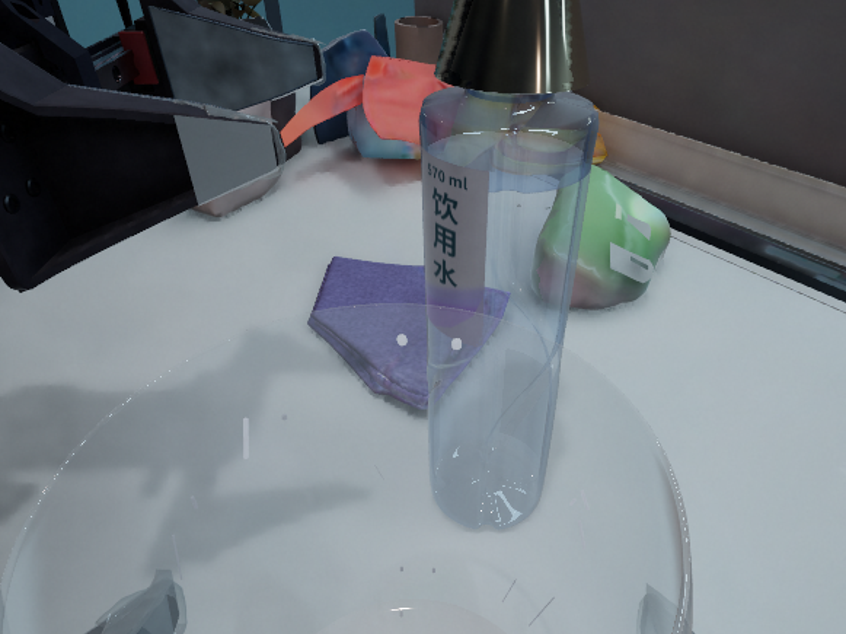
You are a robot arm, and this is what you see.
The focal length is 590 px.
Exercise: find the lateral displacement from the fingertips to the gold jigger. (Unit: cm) 1.4 cm right, more or less.
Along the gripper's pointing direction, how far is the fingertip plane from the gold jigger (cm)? Something like 11.6 cm.
